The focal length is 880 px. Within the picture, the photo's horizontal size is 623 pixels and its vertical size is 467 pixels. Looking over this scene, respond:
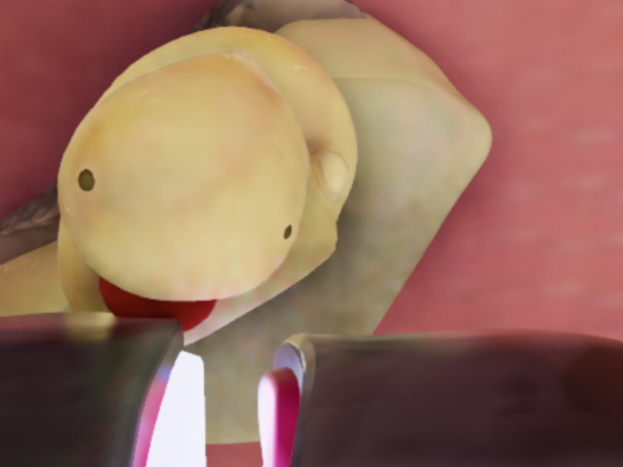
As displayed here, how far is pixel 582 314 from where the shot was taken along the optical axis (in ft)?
0.43

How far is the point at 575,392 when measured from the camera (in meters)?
0.06

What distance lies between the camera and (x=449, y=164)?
9.5 cm

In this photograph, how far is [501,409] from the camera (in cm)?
6.0

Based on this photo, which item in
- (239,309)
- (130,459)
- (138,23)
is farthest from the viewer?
(138,23)

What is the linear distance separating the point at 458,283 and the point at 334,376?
0.226ft

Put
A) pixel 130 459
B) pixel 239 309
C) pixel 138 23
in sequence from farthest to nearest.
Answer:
1. pixel 138 23
2. pixel 239 309
3. pixel 130 459

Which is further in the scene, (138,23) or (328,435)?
(138,23)

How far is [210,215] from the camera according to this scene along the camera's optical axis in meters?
0.06

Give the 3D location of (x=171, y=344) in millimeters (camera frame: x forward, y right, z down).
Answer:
(67, -11, 9)

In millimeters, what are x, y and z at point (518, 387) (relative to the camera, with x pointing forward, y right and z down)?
(64, 15, 11)

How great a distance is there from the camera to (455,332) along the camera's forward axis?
0.237 ft

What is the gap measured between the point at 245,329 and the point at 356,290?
0.045 ft

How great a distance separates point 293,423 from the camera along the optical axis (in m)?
0.07

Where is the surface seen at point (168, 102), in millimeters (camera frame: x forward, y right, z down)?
(63, -10, -9)

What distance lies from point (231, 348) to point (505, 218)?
0.149 ft

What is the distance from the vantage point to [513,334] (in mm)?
70

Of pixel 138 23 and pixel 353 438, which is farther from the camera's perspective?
pixel 138 23

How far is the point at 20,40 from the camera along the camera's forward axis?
0.370ft

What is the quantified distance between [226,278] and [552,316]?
7.8cm

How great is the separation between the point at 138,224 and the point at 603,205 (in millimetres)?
81

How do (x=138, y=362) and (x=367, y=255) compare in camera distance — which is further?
(x=367, y=255)
